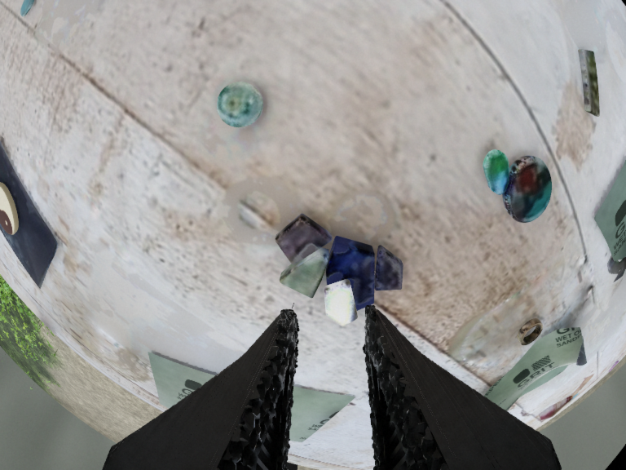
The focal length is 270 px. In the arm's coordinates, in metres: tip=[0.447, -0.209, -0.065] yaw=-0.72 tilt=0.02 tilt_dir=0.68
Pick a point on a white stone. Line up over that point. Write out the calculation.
White stone: pixel (336, 305)
Going straight down, the gripper lands at: (329, 304)
Gap right in the image ≈ 0.003 m
Gap up in the image ≈ 0.000 m
Image right, in the arm's axes = (cos(yaw), sin(yaw)) = (cos(-0.72), sin(-0.72)) = (0.752, -0.659)
Image up, in the arm's axes = (-sin(yaw), cos(yaw)) = (0.659, 0.752)
Move = gap right · image right + gap up · image up = 0.003 · (0.752, -0.659) + 0.000 · (0.659, 0.752) = (0.002, -0.002) m
Target = tip + move = (0.447, -0.209) + (0.002, -0.002) = (0.449, -0.211) m
Distance to move = √(0.002² + (-0.002)²) = 0.003 m
Lined up already (within 0.02 m)? 0.003 < 0.02, so yes
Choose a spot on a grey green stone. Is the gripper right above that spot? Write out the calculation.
Grey green stone: pixel (301, 272)
Going straight down, the gripper lands at: (329, 304)
Gap right in the image ≈ -0.010 m
Gap up in the image ≈ 0.013 m
Image right, in the arm's axes = (cos(yaw), sin(yaw)) = (cos(-0.72), sin(-0.72)) = (0.752, -0.659)
Image up, in the arm's axes = (-sin(yaw), cos(yaw)) = (0.659, 0.752)
Move = gap right · image right + gap up · image up = -0.010 · (0.752, -0.659) + 0.013 · (0.659, 0.752) = (0.001, 0.016) m
Target = tip + move = (0.447, -0.209) + (0.001, 0.016) = (0.448, -0.193) m
Distance to move = √(0.001² + 0.016²) = 0.016 m
Lined up (within 0.02 m)? 0.016 < 0.02, so yes
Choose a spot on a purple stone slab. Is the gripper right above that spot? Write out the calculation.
Purple stone slab: pixel (394, 268)
Going straight down, the gripper lands at: (329, 304)
Gap right in the image ≈ 0.027 m
Gap up in the image ≈ 0.012 m
Image right, in the arm's axes = (cos(yaw), sin(yaw)) = (cos(-0.72), sin(-0.72)) = (0.752, -0.659)
Image up, in the arm's axes = (-sin(yaw), cos(yaw)) = (0.659, 0.752)
Move = gap right · image right + gap up · image up = 0.027 · (0.752, -0.659) + 0.012 · (0.659, 0.752) = (0.028, -0.009) m
Target = tip + move = (0.447, -0.209) + (0.028, -0.009) = (0.475, -0.218) m
Distance to move = √(0.028² + (-0.009)²) = 0.029 m
Lined up (within 0.02 m)? 0.029 ≥ 0.02, so no
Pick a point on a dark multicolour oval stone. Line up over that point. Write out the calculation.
Dark multicolour oval stone: pixel (530, 186)
Going straight down, the gripper lands at: (329, 304)
Gap right in the image ≈ 0.087 m
Gap up in the image ≈ 0.047 m
Image right, in the arm's axes = (cos(yaw), sin(yaw)) = (cos(-0.72), sin(-0.72)) = (0.752, -0.659)
Image up, in the arm's axes = (-sin(yaw), cos(yaw)) = (0.659, 0.752)
Move = gap right · image right + gap up · image up = 0.087 · (0.752, -0.659) + 0.047 · (0.659, 0.752) = (0.096, -0.022) m
Target = tip + move = (0.447, -0.209) + (0.096, -0.022) = (0.543, -0.231) m
Distance to move = √(0.096² + (-0.022)²) = 0.098 m
Lined up already (within 0.02 m)? 0.098 ≥ 0.02, so no
